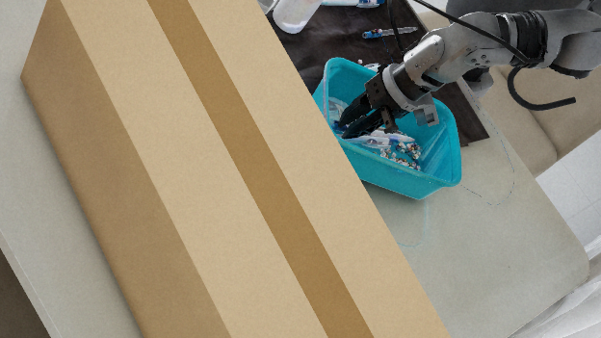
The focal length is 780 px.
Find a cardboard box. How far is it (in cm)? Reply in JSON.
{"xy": [283, 322], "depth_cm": 68.8}
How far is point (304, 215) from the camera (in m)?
0.761
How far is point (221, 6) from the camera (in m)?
0.844
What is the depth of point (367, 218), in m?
0.803
